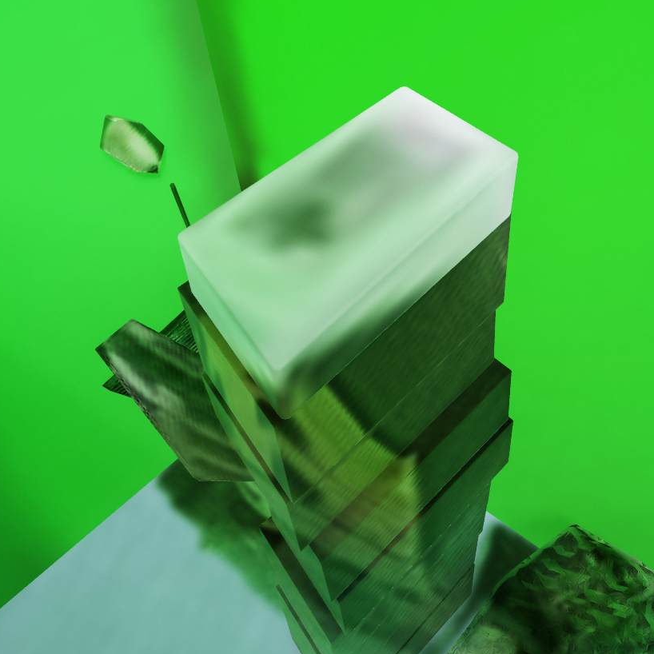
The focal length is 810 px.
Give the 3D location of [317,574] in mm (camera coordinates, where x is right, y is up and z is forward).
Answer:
(-6, -170, 558)

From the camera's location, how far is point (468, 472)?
619 mm

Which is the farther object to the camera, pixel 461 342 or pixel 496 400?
pixel 496 400

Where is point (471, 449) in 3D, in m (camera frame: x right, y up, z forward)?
(0.108, -0.092, 0.603)

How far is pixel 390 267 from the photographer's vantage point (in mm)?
406

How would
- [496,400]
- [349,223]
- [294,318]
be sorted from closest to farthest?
1. [294,318]
2. [349,223]
3. [496,400]

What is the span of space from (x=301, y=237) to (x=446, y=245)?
0.079m

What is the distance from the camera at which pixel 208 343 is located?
0.468 m

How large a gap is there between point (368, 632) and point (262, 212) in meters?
0.393

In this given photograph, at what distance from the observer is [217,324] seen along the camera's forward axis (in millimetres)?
443

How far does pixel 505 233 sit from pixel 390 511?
0.680 feet

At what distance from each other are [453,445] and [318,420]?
168mm

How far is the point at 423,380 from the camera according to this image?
0.521 metres

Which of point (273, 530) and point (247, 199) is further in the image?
point (273, 530)

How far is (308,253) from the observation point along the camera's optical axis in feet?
1.367

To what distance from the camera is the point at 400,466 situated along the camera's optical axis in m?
0.550

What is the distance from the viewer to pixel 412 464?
0.549 meters
